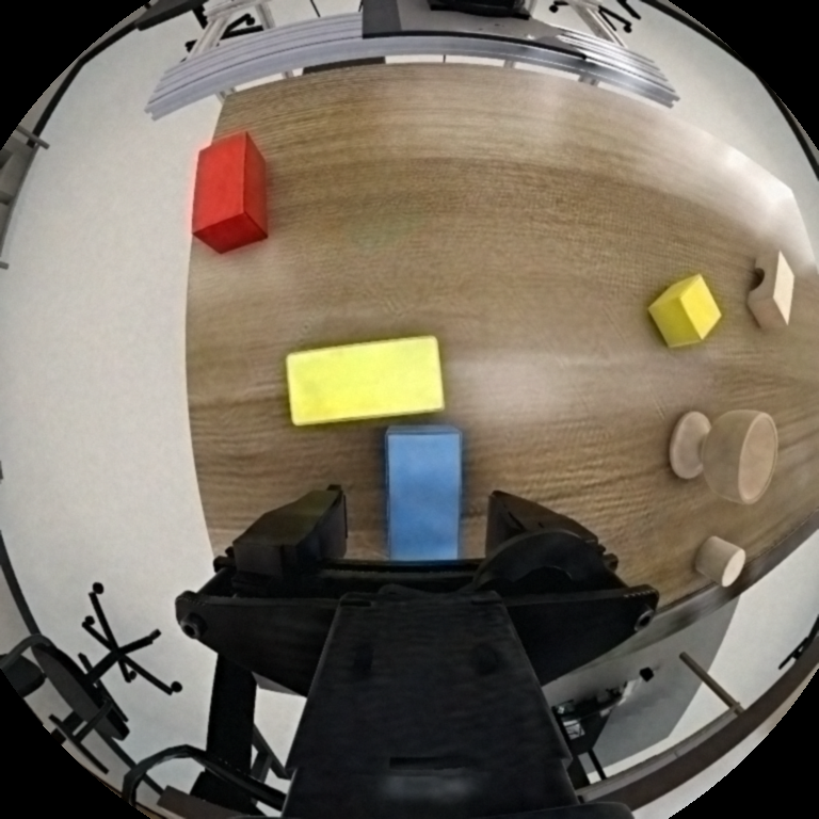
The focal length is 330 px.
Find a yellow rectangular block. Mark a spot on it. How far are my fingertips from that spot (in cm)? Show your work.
Where the fingertips would meet: at (416, 520), depth ≈ 11.4 cm
Yellow rectangular block: at (384, 367), depth ≈ 12.7 cm
Forward = object depth − fingertip depth = 12.7 − 11.4 = 1.3 cm
Right of the fingertips ≈ -1.2 cm
Down from the fingertips ≈ -5.5 cm
Total distance = √(forward² + right² + down²) = √(1.3² + (-1.2)² + (-5.5)²) = 5.8 cm
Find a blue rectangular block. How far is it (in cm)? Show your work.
Location: (436, 469)
Edge pixels: (387, 492), (461, 492)
Size in pixels = 461 − 387 = 74 px
Actual size ≈ 2.9 cm
Distance = focal length × actual size ÷ size in pixels = 330 × 2.9 ÷ 74 = 12.9 cm
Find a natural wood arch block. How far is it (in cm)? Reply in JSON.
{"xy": [769, 301], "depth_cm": 13.1}
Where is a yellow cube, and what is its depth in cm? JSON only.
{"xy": [695, 311], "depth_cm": 12.6}
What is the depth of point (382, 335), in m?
0.155
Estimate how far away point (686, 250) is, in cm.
15.3
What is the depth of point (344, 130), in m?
0.149
